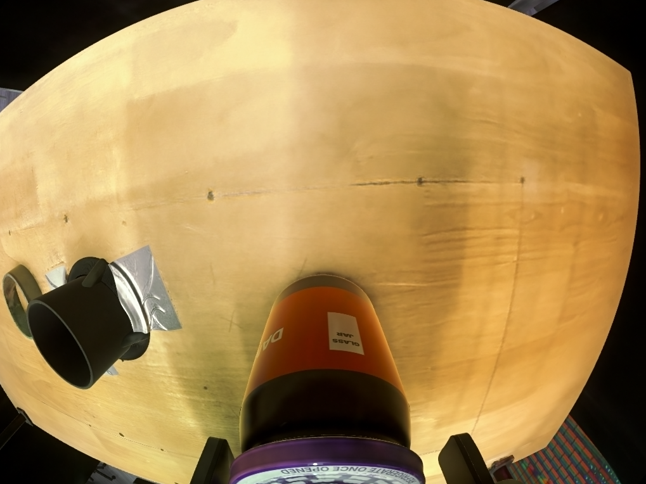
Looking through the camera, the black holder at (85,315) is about 0.135 meters away.
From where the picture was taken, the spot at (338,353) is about 0.095 meters away.
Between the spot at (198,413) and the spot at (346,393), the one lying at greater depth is the spot at (198,413).
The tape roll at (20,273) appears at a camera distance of 0.165 meters.
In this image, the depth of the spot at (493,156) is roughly 0.160 meters.
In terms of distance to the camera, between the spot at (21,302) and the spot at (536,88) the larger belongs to the spot at (21,302).
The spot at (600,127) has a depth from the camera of 0.149 meters.
